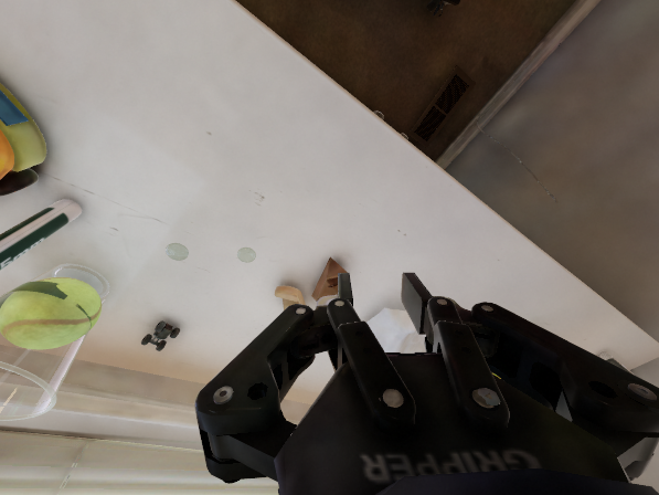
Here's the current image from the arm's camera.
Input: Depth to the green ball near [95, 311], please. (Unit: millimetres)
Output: approx. 248 millimetres
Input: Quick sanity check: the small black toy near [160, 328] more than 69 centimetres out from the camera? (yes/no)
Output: no
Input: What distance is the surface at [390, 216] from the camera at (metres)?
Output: approx. 0.255 metres
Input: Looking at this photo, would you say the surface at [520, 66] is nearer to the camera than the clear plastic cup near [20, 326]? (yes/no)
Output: no
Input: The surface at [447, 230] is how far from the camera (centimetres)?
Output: approx. 27.2 centimetres
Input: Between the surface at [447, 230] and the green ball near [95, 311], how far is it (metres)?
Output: approx. 0.364 metres
